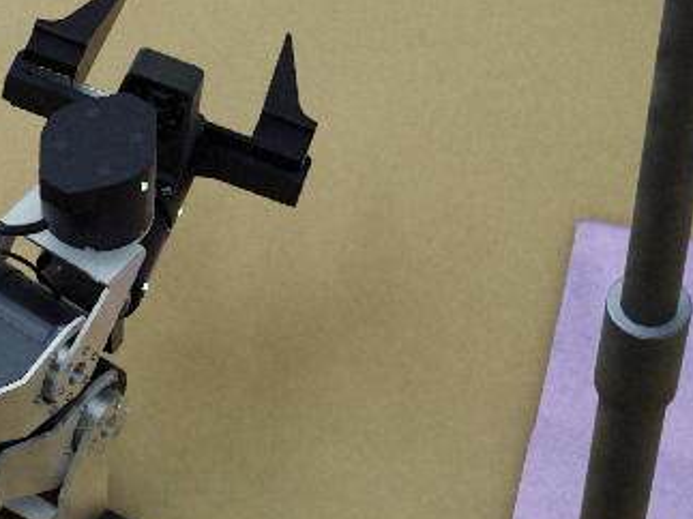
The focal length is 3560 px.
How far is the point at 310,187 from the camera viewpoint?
2.056 meters

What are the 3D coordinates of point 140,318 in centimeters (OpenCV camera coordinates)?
(-11.5, 3.3, 199.1)

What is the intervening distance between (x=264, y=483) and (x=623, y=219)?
279 millimetres

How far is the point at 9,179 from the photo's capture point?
6.726ft

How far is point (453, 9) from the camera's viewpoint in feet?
7.046

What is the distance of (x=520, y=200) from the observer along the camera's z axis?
205.7cm

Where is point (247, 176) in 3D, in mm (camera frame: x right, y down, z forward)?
(-52, -43, 1864)

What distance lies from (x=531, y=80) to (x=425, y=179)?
0.101m

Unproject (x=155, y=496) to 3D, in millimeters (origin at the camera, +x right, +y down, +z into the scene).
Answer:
(-103, 128, 1917)

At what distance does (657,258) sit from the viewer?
1.311 meters

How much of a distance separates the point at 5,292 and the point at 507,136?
430 mm

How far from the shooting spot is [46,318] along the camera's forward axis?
1750 mm

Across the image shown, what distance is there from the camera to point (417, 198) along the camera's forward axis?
6.741 feet

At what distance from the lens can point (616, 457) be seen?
1412 mm

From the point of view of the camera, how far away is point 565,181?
2.067 meters

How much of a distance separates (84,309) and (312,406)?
0.647 feet

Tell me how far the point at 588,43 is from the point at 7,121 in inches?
13.85
